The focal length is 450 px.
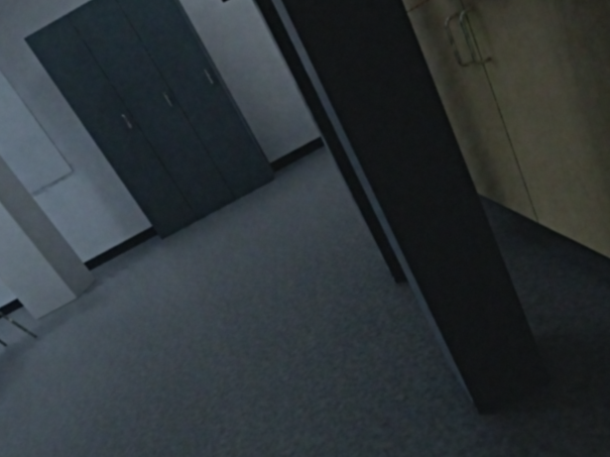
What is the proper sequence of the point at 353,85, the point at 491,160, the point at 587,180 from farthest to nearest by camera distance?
the point at 491,160 > the point at 587,180 > the point at 353,85

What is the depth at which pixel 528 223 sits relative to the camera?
1.293 meters

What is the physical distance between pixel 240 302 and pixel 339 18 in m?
1.429

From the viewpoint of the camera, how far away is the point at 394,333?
1.139 meters

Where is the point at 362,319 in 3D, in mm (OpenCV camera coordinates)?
(165, 261, 1276)

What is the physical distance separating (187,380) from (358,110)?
1.170 m

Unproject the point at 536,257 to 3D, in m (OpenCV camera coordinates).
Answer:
(0.592, 0.074, 1.127)

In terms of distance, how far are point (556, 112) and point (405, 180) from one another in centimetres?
31.6

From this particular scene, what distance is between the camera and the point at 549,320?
907 mm

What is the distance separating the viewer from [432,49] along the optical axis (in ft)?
3.781

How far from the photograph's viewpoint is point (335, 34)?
1.972 feet

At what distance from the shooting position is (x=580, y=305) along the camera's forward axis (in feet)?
2.952

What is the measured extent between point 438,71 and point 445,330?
744 mm

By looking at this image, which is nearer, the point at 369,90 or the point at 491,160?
the point at 369,90

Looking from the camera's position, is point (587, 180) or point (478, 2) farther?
point (478, 2)

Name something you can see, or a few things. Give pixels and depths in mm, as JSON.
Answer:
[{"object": "door", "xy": [586, 127], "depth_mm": 690}]

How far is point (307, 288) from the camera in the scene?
65.15 inches

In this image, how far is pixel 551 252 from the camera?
1.112 meters
